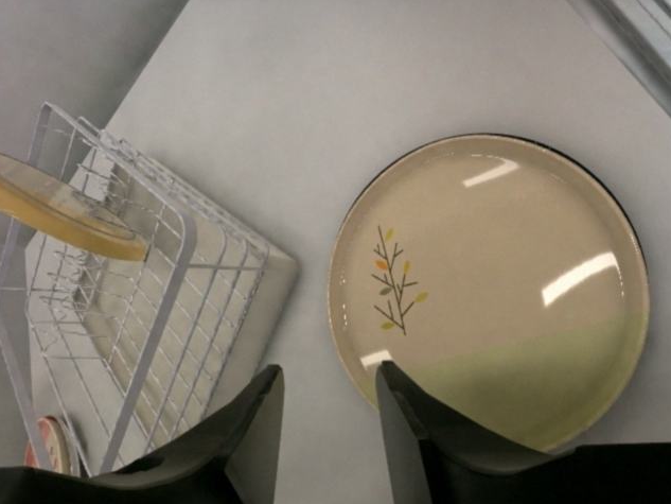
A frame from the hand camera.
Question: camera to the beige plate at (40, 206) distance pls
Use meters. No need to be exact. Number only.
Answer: 0.36

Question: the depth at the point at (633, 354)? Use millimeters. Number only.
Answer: 198

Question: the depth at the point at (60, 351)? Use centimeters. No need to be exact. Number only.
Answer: 76

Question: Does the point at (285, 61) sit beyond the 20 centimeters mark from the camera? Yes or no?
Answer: Yes.

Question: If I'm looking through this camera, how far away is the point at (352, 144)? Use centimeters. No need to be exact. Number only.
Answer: 37

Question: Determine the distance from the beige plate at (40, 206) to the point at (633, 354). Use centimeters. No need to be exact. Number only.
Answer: 47

